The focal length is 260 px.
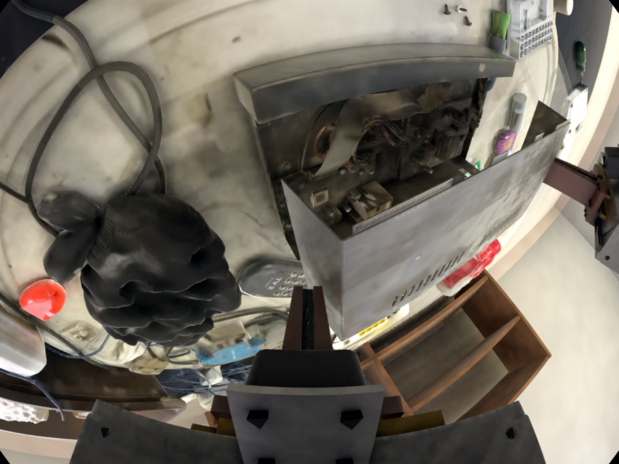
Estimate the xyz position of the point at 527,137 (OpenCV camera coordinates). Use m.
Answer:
(0.216, -0.093, 0.183)

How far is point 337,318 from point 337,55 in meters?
0.150

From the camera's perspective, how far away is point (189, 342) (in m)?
0.188

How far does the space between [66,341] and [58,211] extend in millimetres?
200

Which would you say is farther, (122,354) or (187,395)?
(187,395)

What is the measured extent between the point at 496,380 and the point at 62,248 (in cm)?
173.8

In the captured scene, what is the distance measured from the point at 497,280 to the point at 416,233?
1838 mm

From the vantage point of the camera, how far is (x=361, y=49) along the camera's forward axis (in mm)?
133

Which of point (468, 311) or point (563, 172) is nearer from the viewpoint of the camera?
point (563, 172)

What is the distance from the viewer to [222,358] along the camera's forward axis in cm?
30.5

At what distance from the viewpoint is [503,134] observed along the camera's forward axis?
0.953 ft

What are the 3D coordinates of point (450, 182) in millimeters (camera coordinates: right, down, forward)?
(54, -19, 89)

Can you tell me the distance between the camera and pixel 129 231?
10.8 cm

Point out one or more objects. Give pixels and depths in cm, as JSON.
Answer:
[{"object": "grey metal casing cover", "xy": [441, 242], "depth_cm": 12.7}, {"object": "dark grey cord", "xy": [137, 71], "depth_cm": 9.3}]

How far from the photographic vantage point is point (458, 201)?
0.102 metres

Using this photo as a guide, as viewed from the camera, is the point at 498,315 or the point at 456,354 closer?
the point at 498,315

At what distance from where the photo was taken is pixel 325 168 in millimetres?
177

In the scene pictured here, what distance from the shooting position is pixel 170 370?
0.412 meters
